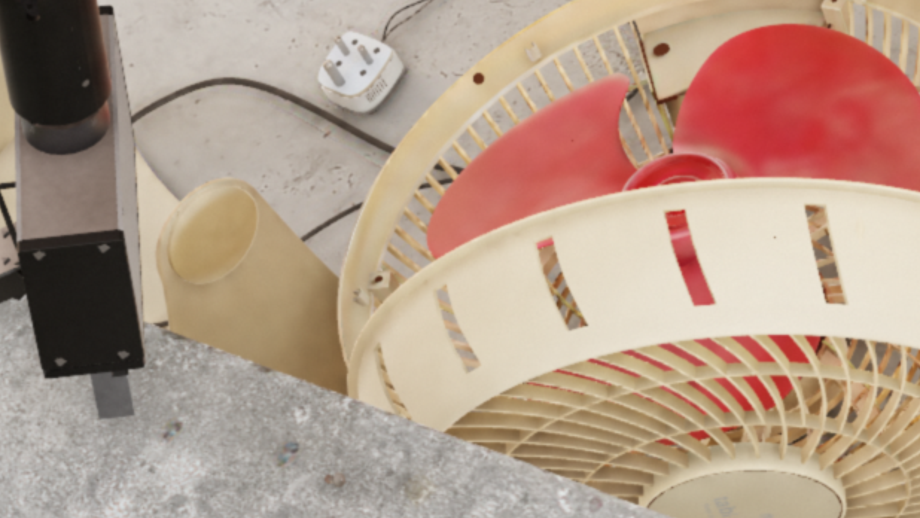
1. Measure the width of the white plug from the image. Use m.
0.05 meters.
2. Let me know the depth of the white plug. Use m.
2.26 meters.
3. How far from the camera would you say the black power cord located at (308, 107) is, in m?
2.27 meters.
